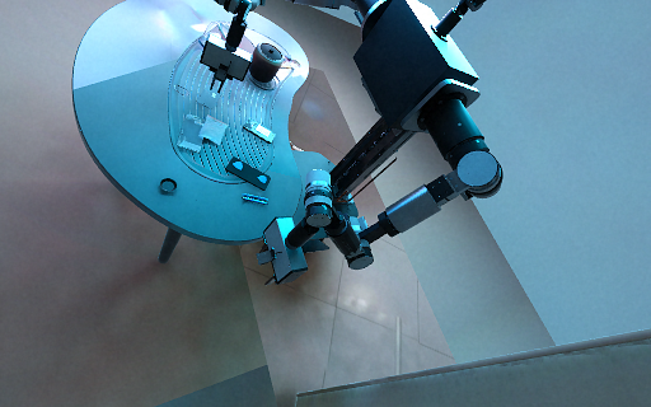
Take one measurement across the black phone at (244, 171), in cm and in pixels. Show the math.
Physical span ≈ 13.9 cm
Opposite edges: (228, 162), (268, 184)
Apparent span = √((268 − 228)² + (184 − 162)²) = 46 px
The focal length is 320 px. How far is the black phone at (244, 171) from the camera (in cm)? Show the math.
Depth = focal length × physical span ÷ apparent span = 320 × 13.9 ÷ 46 = 96.7 cm
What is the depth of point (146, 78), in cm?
102.1
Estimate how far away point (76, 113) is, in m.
0.841
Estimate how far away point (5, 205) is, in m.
1.208
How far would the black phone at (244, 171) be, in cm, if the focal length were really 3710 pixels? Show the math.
Depth = focal length × physical span ÷ apparent span = 3710 × 13.9 ÷ 46 = 1121.1 cm
